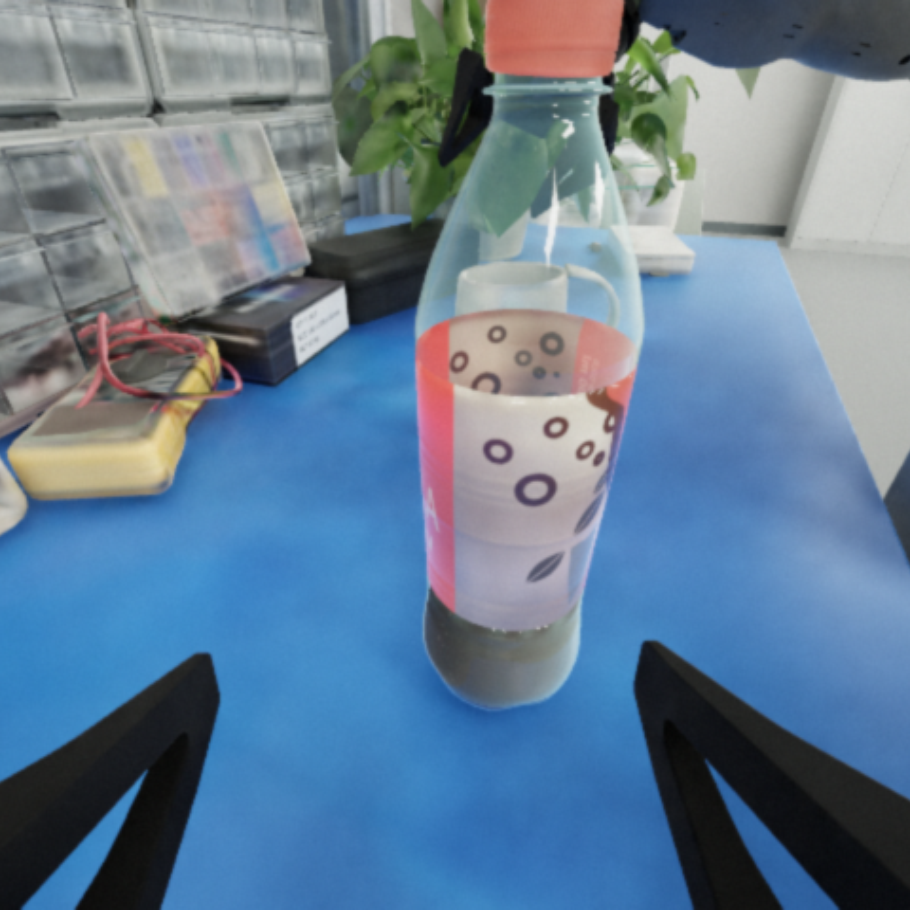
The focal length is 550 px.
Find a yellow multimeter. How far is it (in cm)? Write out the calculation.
Position in the image: (103, 431)
Edges: (35, 420), (176, 466)
Size in the image = √((176 − 35)² + (466 − 420)²) = 148 px
True size ≈ 8.6 cm
Distance from the camera = focal length × true size ÷ size in the image = 550 × 8.6 ÷ 148 = 32.0 cm
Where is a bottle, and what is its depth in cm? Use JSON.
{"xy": [526, 218], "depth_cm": 12.4}
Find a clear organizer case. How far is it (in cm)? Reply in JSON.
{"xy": [171, 222], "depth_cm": 43.0}
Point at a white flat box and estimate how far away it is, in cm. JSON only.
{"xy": [647, 243], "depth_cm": 77.2}
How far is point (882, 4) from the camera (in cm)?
46.3
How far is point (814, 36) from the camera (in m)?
0.482
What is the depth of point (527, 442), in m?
0.144
